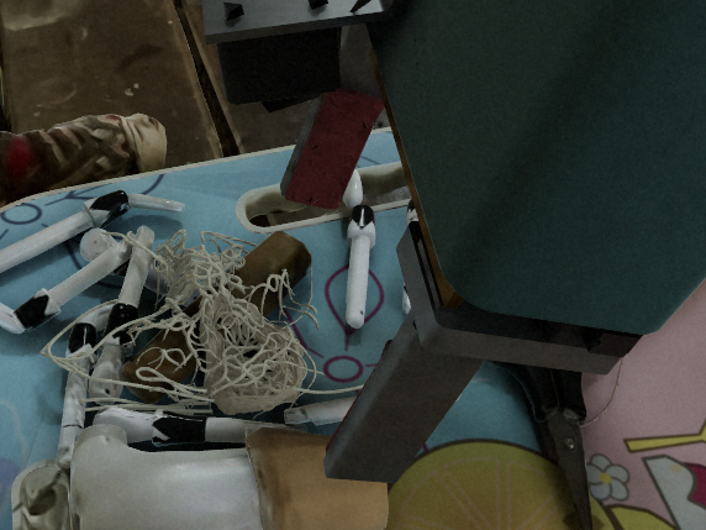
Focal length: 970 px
Is the distance from the camera to the white rod @ (38, 315) smaller than the distance from the camera to the spot at (75, 475)? Reply YES or NO. NO
how far past the spot at (702, 178) is the black scissors @ (544, 391), depth-wise About 24.4cm
Depth of the spot at (45, 409) from the viewer? About 38.2cm
Calculate the distance from the spot at (480, 413) to the white rod @ (38, 315). About 18.5cm
Check whether the distance from the camera to the spot at (480, 413) is below 66cm. Reply YES or NO. YES
Please report the distance between the lens and the spot at (648, 250). About 14.5cm
